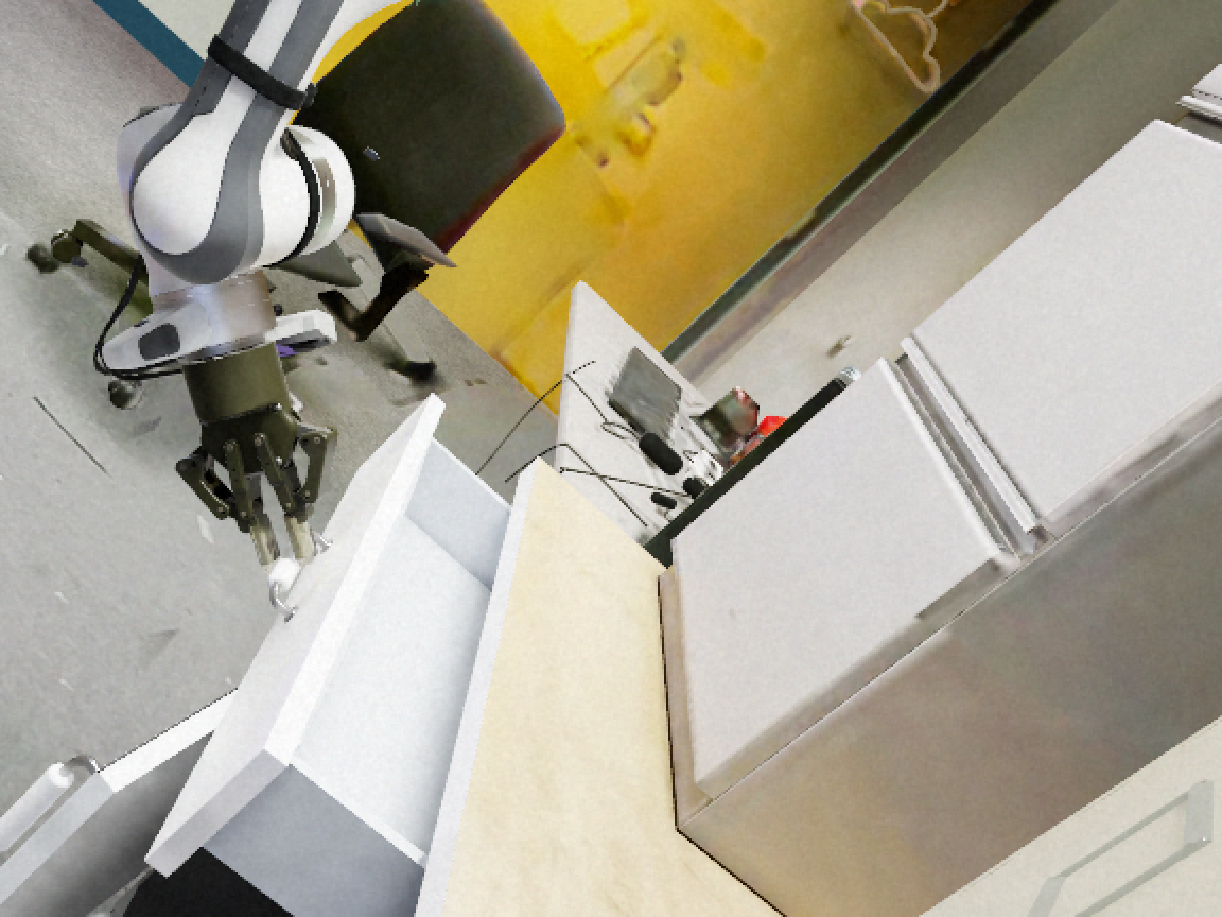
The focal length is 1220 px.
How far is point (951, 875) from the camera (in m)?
0.917
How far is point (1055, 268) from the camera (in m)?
1.002
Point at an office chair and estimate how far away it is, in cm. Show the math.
Location: (421, 198)
Edges: (335, 65), (467, 231)
Span in pixels = sqrt((467 - 335)**2 + (231 - 65)**2) = 212 px
True span ~ 43.2 cm
Depth = focal length * true span / span in pixels = 1220 * 43.2 / 212 = 248.6 cm
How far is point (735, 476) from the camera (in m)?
1.625
